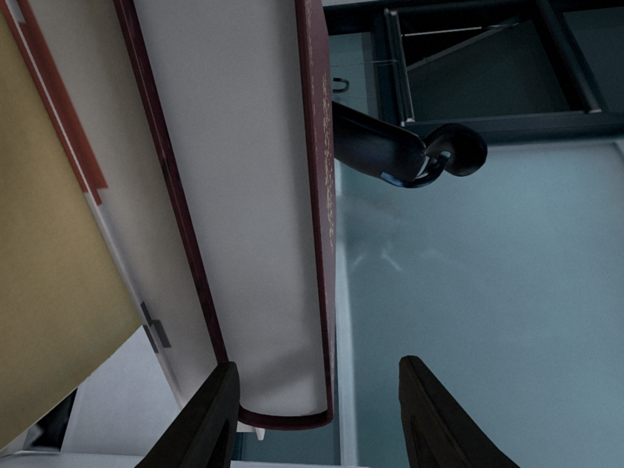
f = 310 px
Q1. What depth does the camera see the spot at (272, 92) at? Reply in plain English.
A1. The range from the camera to the spot at (272, 92) is 7.7 centimeters.

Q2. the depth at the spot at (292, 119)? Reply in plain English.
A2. In this image, the depth of the spot at (292, 119) is roughly 7.9 centimeters.

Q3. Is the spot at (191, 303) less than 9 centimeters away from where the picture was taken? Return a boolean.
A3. False

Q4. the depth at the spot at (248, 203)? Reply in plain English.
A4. The photo places the spot at (248, 203) at a depth of 9.0 centimeters.

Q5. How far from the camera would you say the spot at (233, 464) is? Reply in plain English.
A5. From the viewpoint of this photo, the spot at (233, 464) is 68.3 centimeters away.

